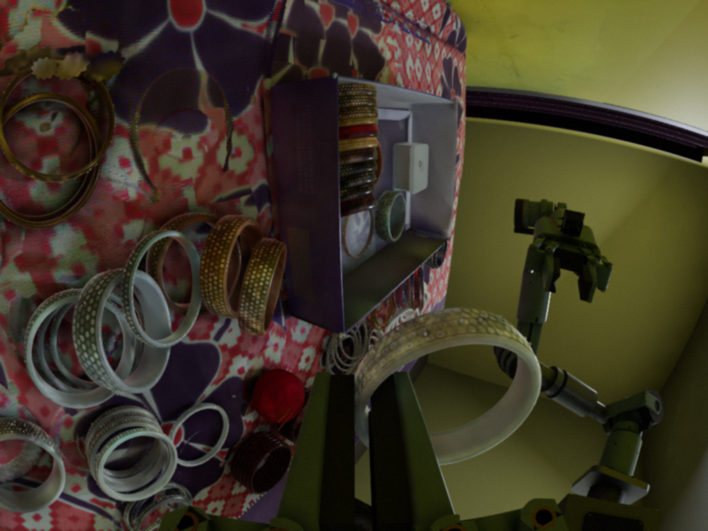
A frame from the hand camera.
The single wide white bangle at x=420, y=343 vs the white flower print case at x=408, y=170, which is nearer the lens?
The single wide white bangle

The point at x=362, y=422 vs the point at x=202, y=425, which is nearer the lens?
The point at x=362, y=422

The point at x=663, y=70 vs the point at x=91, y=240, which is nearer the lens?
The point at x=91, y=240

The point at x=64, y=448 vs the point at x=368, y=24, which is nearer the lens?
The point at x=64, y=448

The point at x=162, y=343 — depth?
About 15.6 cm

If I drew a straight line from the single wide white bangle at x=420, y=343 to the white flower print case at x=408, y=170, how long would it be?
About 36.2 cm

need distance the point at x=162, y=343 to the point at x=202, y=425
About 12.9 cm

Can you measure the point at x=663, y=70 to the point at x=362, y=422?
About 88.4 cm

